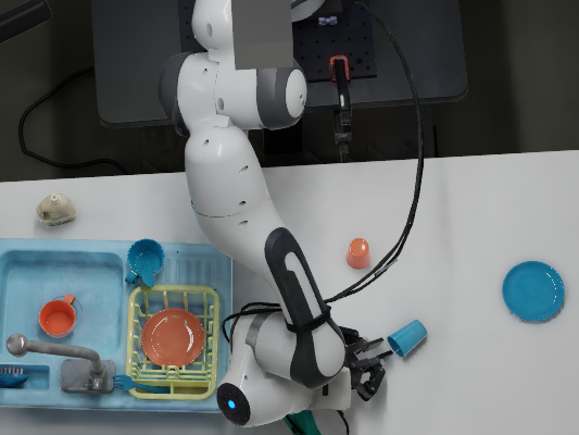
(1) What distance separates the blue plate at (x=525, y=293) from the camera? Give it in feet. Round it. Digits only.
Solution: 14
(2) What distance separates pixel (x=365, y=432) from the camera? Give it in feet. Round it. Digits only.
Solution: 14
(3) What distance separates the red cup at (x=53, y=320) from the camera? Give it in feet. Round it. Digits only.
Solution: 14
